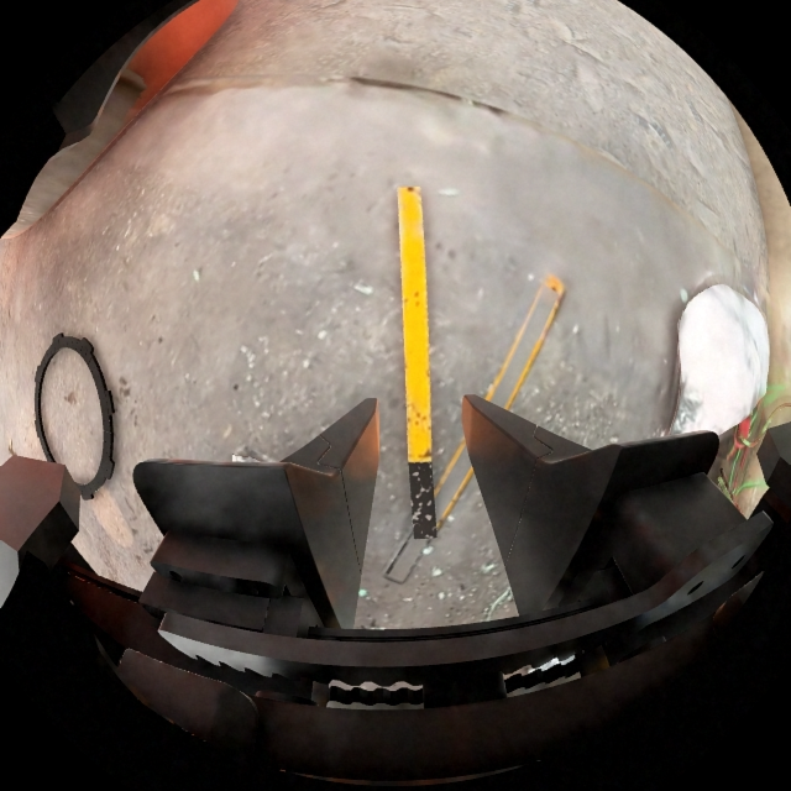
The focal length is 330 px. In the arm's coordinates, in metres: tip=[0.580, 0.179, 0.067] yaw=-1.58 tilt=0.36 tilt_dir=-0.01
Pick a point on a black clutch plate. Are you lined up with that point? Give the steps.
Black clutch plate: at (106, 397)
Going straight down, the gripper lands at: (414, 400)
Error right in the image: about -0.186 m
Error up in the image: about 0.008 m
Image right, in the arm's axes = (cos(yaw), sin(yaw)) = (cos(-1.58), sin(-1.58)) = (-0.009, -1.000)
Image up, in the arm's axes = (-sin(yaw), cos(yaw)) = (1.000, -0.009)
Move = error right * image right + error up * image up = -0.186 * (-0.009, -1.000) + 0.008 * (1.000, -0.009) = (0.010, 0.186) m
New position = tip + move = (0.580, 0.179) + (0.010, 0.186) = (0.590, 0.365) m
Distance to move = sqrt(0.010^2 + 0.186^2) = 0.186 m
Lined up (within 0.02 m)? 0.186 >= 0.02, so no
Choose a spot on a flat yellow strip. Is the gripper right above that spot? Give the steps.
Flat yellow strip: at (422, 455)
Going straight down, the gripper lands at: (414, 400)
Error right in the image: about 0.002 m
Error up in the image: about -0.026 m
Image right, in the arm's axes = (cos(yaw), sin(yaw)) = (cos(-1.58), sin(-1.58)) = (-0.009, -1.000)
Image up, in the arm's axes = (-sin(yaw), cos(yaw)) = (1.000, -0.009)
Move = error right * image right + error up * image up = 0.002 * (-0.009, -1.000) + (-0.026) * (1.000, -0.009) = (-0.026, -0.002) m
New position = tip + move = (0.580, 0.179) + (-0.026, -0.002) = (0.554, 0.177) m
Distance to move = sqrt((-0.026)^2 + (-0.002)^2) = 0.026 m
Lined up (within 0.02 m)? 0.026 >= 0.02, so no
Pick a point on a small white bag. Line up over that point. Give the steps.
Small white bag: at (738, 360)
Going straight down, the gripper lands at: (414, 400)
Error right in the image: about 0.210 m
Error up in the image: about 0.019 m
Image right, in the arm's axes = (cos(yaw), sin(yaw)) = (cos(-1.58), sin(-1.58)) = (-0.009, -1.000)
Image up, in the arm's axes = (-sin(yaw), cos(yaw)) = (1.000, -0.009)
Move = error right * image right + error up * image up = 0.210 * (-0.009, -1.000) + 0.019 * (1.000, -0.009) = (0.017, -0.210) m
New position = tip + move = (0.580, 0.179) + (0.017, -0.210) = (0.597, -0.031) m
Distance to move = sqrt(0.017^2 + (-0.210)^2) = 0.211 m
Lined up before the move (within 0.02 m)? 0.211 >= 0.02, so no
